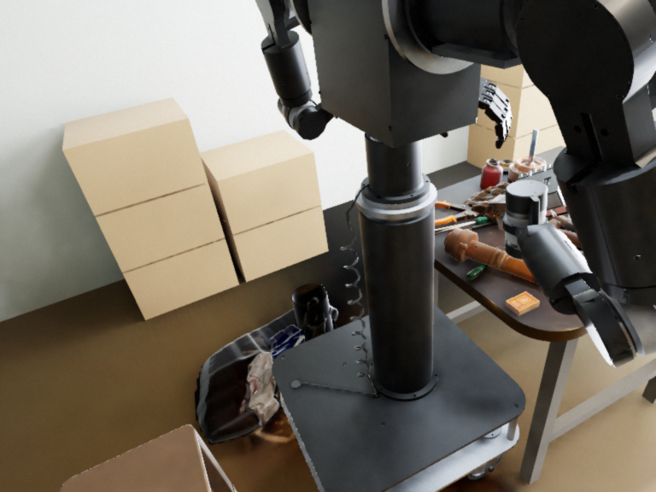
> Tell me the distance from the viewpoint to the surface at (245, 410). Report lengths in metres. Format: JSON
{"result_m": 1.65}
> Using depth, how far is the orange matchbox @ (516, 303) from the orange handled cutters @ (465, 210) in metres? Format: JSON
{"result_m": 0.42}
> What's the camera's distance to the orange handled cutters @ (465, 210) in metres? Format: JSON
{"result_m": 1.31}
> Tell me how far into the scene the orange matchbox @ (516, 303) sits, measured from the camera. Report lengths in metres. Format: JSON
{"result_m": 0.96}
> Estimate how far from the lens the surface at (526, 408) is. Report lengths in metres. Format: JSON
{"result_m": 1.58}
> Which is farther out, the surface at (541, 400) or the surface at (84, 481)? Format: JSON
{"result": "surface at (541, 400)"}
